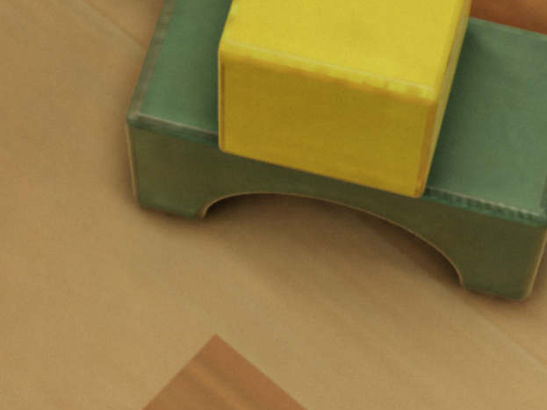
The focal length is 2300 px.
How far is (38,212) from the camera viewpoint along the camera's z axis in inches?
13.73

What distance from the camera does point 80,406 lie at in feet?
1.101

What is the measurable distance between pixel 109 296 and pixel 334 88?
64mm

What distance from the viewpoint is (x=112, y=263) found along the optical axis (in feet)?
1.133

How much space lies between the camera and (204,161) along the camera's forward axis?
0.328 m

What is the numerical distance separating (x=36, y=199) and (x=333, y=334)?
50mm

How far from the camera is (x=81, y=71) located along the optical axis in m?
0.359

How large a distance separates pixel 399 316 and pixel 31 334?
2.16 inches

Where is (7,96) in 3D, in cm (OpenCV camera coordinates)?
(-4.1, -1.7, 35.7)

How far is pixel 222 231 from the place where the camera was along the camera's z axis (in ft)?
1.141

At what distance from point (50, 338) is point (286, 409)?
37mm

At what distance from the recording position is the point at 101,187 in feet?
1.150

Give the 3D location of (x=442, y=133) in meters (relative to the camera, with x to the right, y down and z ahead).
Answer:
(0.024, -0.010, 0.323)

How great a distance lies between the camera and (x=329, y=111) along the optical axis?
301mm

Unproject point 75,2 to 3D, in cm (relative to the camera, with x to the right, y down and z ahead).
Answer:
(-3.1, -3.2, 36.4)

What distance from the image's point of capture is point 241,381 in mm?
338
